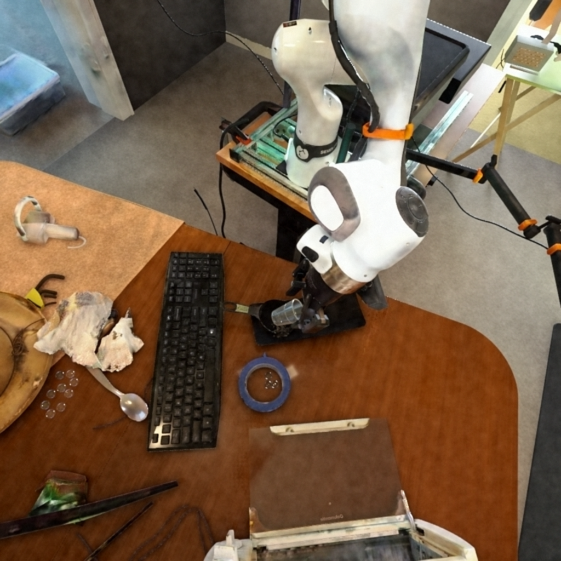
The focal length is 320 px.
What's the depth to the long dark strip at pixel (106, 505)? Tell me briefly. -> 21.1 in.
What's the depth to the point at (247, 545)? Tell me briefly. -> 19.8 in.
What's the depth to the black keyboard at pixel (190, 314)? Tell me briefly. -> 28.6 in.
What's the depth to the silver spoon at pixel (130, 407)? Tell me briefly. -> 25.2 in.
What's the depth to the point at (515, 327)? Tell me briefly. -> 64.5 in.
